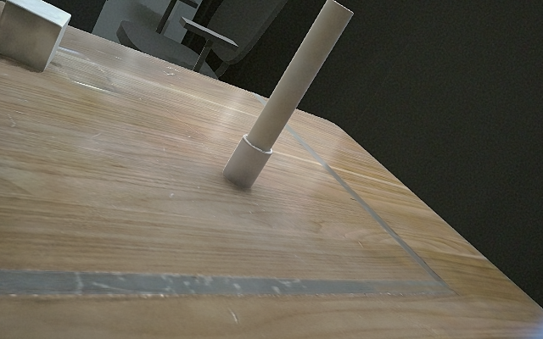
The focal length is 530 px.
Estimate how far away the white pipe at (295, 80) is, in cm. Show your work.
Physical span ≈ 19.4 cm
Edges: (234, 183), (341, 5)
Span in pixels = sqrt((341 - 234)^2 + (183 - 5)^2) = 208 px
Distance from the camera = focal length * physical span / span in pixels = 530 * 19.4 / 208 = 49.4 cm
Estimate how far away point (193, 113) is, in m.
0.64
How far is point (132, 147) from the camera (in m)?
0.47
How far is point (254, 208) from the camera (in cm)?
49.9
